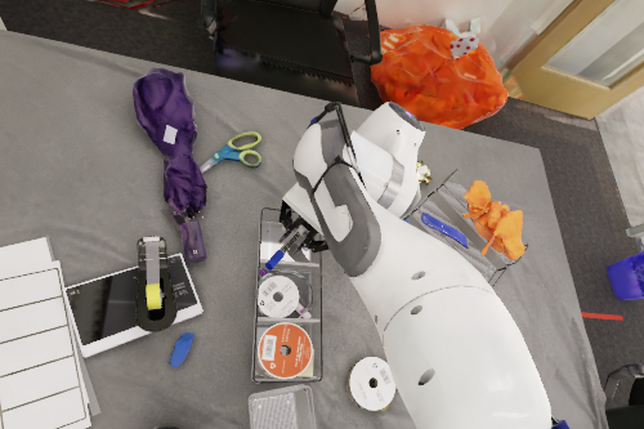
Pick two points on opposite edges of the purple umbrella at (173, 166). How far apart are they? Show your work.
Real span ≈ 38.7 cm
Edges: (158, 68), (188, 262)
Span in the image = √((188 - 158)² + (262 - 68)²) = 196 px
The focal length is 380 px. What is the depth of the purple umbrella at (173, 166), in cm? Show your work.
Distance = focal length × real span / span in the image = 380 × 38.7 / 196 = 75.0 cm
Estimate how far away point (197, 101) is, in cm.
85.2
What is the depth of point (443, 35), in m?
1.923
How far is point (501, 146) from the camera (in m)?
1.164
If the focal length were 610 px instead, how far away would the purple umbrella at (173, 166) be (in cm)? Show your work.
Distance = focal length × real span / span in the image = 610 × 38.7 / 196 = 120.4 cm
